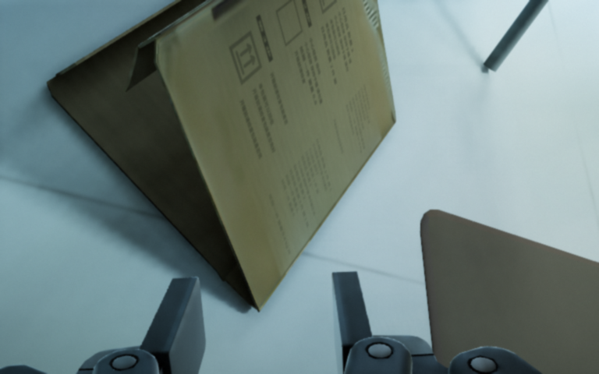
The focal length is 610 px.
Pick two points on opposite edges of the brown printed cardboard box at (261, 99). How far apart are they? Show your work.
True size ≈ 20.8 cm
Endpoints: (171, 2), (346, 190)
Size in the image = sqrt((346 - 171)^2 + (190 - 2)^2) = 257 px
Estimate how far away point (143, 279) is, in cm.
39.4
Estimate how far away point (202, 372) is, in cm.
39.6
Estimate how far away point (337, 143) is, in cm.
50.5
